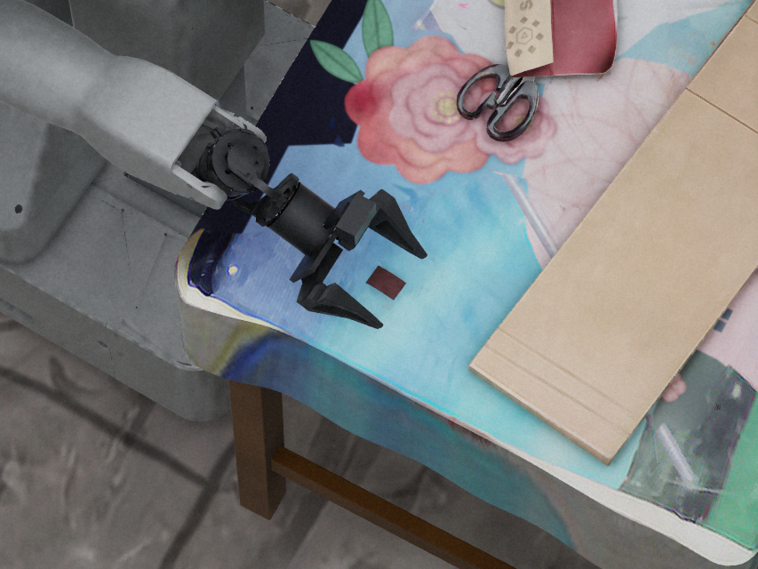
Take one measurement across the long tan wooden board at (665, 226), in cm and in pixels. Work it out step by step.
True size ~ 18.1 cm
Opposite edges: (610, 183), (743, 286)
Size in pixels = sqrt((743 - 610)**2 + (286 - 183)**2) = 168 px
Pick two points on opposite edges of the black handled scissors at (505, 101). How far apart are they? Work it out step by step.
True size ~ 8.3 cm
Opposite edges: (471, 76), (531, 120)
Size in pixels = sqrt((531 - 471)**2 + (120 - 76)**2) = 74 px
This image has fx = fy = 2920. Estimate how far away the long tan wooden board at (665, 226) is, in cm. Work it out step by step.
Distance from the camera = focal length * true size / size in pixels = 2920 * 18.1 / 168 = 314.6 cm
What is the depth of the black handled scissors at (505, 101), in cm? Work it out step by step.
Distance from the camera = focal length * true size / size in pixels = 2920 * 8.3 / 74 = 327.5 cm
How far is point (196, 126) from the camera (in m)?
2.964
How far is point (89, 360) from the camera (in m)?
3.844
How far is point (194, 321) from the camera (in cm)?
312.9
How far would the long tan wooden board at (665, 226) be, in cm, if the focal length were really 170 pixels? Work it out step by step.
Distance from the camera = focal length * true size / size in pixels = 170 * 18.1 / 168 = 18.3 cm
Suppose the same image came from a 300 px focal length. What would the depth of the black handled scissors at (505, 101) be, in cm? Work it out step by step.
Distance from the camera = focal length * true size / size in pixels = 300 * 8.3 / 74 = 33.6 cm
